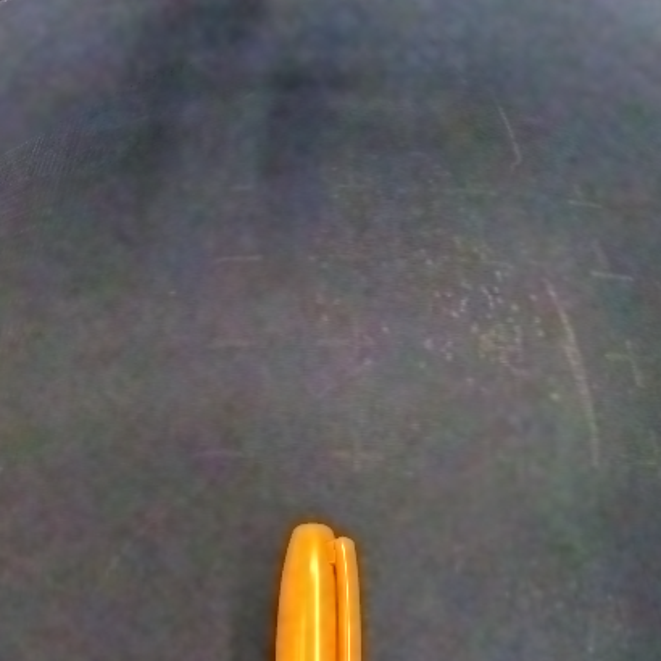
[request] i need the depth for pixel (237, 232)
(1) 5 inches
(2) 9 inches
(3) 3 inches
[reply] 2
[request] checking depth order, pixel (371, 42) or pixel (307, 447) nearer the camera?
(1) pixel (371, 42)
(2) pixel (307, 447)
[reply] 2
[request] Say the depth of pixel (515, 13).
(1) 14 inches
(2) 7 inches
(3) 3 inches
[reply] 1
[request] Guess how far pixel (568, 349) is from the lens.
(1) 5 inches
(2) 8 inches
[reply] 2
[request] Between pixel (203, 573) and pixel (415, 120), what's closest to the camera?
(1) pixel (203, 573)
(2) pixel (415, 120)
[reply] 1
[request] How far do you reckon pixel (568, 349) is from pixel (415, 120)?
(1) 1 inch
(2) 5 inches
(3) 2 inches
(4) 3 inches
[reply] 2
[request] Work out how far pixel (237, 232) is from pixel (371, 42).
(1) 27 inches
(2) 14 inches
(3) 7 inches
[reply] 3
